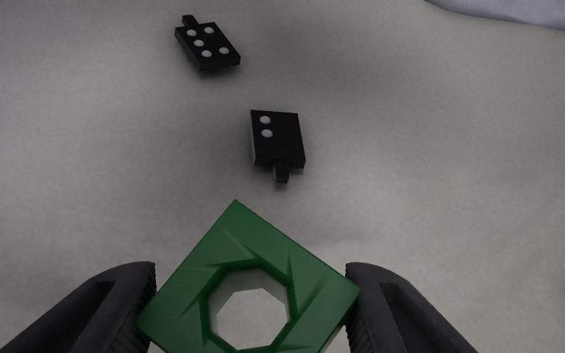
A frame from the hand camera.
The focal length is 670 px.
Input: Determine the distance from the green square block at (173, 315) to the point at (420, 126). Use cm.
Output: About 38.2 cm apart.
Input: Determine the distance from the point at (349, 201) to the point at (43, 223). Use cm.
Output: About 17.0 cm apart.
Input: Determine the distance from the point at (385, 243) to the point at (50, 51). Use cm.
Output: About 25.0 cm apart.
